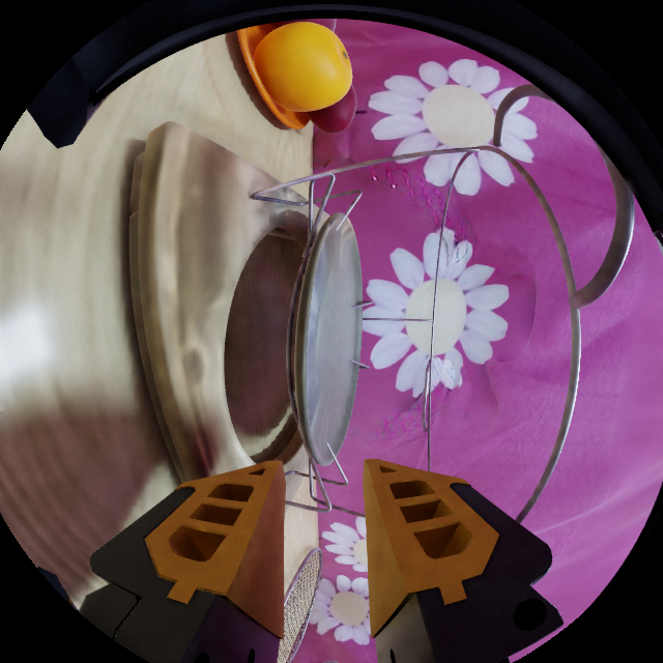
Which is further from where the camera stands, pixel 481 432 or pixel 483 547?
pixel 481 432

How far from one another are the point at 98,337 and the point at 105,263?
2.5 centimetres

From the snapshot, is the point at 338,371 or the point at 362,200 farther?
the point at 362,200

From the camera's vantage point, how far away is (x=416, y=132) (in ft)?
0.683

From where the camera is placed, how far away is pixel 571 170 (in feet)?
0.531

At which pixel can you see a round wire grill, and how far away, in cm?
(296, 576), 21.9 cm

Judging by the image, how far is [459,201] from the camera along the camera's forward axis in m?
0.224

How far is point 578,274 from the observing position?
190 millimetres

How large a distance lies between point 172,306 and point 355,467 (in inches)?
13.44

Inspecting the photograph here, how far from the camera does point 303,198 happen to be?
6.60 inches

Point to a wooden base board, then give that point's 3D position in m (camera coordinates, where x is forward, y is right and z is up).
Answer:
(201, 267), at (0.081, -0.045, 0.022)

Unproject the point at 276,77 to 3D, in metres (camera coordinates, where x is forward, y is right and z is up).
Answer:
(0.103, -0.034, 0.156)

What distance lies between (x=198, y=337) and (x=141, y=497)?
75mm

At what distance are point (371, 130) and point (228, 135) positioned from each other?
180 mm

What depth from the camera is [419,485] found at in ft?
0.203

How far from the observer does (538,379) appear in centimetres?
24.6

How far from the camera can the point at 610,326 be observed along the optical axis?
19.9 cm

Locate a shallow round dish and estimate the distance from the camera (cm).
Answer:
(326, 380), 15.3 cm

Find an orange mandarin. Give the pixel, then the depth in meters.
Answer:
[305, 60], 0.093 meters

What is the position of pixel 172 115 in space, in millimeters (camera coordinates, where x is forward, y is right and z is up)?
(71, -70, 95)

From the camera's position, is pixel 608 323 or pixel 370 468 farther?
pixel 608 323
